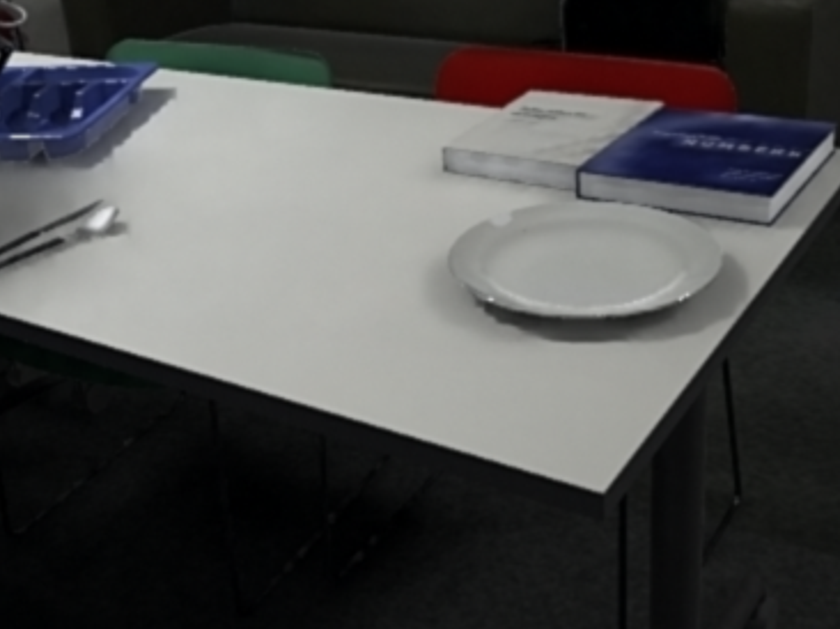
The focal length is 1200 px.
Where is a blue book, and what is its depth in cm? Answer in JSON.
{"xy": [724, 154], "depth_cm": 133.4}
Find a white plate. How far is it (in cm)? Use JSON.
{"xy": [625, 251], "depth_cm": 119.8}
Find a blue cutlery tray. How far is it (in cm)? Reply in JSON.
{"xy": [67, 97], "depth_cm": 182.2}
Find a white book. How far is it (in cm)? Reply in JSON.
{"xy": [549, 136], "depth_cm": 144.3}
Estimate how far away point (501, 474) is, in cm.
90.0
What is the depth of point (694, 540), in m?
1.288
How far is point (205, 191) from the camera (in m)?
1.468
